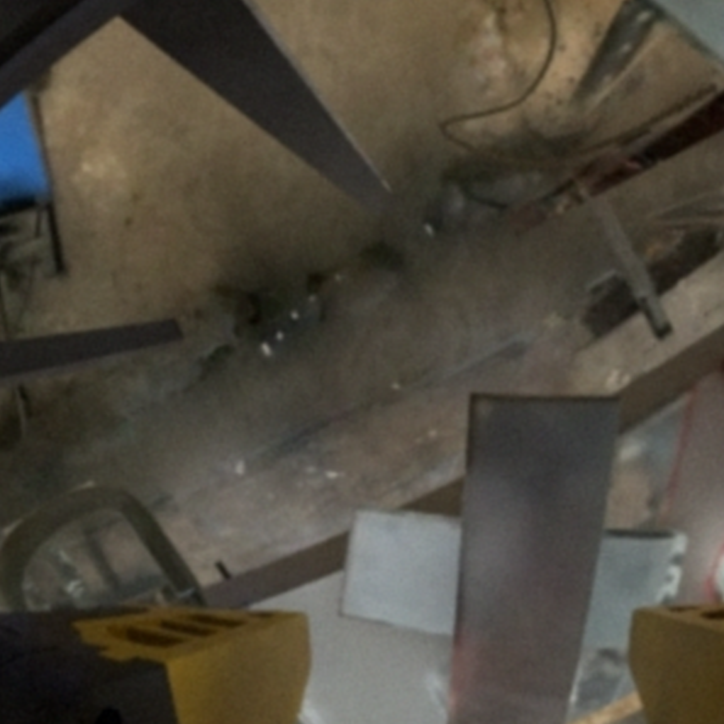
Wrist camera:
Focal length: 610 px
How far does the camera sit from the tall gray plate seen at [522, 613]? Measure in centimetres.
approx. 17cm
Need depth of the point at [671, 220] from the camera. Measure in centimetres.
approx. 24cm
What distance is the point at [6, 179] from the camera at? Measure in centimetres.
approx. 94cm
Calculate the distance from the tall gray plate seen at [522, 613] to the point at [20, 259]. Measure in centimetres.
approx. 122cm
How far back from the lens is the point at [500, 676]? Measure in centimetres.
approx. 17cm
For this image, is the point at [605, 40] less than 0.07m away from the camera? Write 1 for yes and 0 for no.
0
